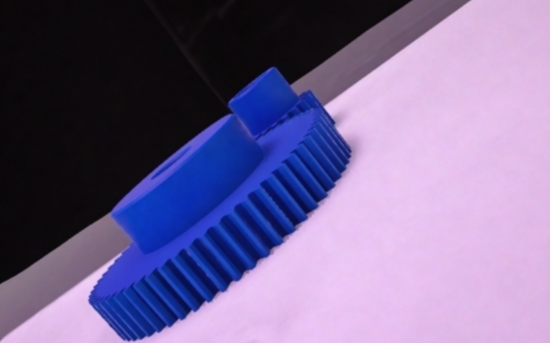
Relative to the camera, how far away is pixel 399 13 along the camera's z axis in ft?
1.007

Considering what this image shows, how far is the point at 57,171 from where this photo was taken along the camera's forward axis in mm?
928

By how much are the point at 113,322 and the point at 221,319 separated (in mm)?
35

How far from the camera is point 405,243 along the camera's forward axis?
90mm

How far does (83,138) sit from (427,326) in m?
0.903

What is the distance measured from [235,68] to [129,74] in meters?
0.197

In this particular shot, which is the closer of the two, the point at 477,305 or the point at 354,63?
the point at 477,305

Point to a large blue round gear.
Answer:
(181, 224)

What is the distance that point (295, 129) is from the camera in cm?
15.1

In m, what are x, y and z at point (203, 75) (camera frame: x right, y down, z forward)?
(-0.080, -0.108, 0.829)

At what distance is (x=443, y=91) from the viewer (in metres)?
0.140

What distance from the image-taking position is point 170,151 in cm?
96.2

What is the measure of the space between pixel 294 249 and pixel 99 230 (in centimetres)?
32.9

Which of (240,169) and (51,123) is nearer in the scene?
(240,169)

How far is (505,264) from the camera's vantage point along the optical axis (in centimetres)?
7.0

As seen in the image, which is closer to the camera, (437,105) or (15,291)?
(437,105)

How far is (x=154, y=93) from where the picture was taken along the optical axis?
3.129 ft

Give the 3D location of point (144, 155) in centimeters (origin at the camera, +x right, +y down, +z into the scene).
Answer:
(-17.0, -2.1, 95.2)
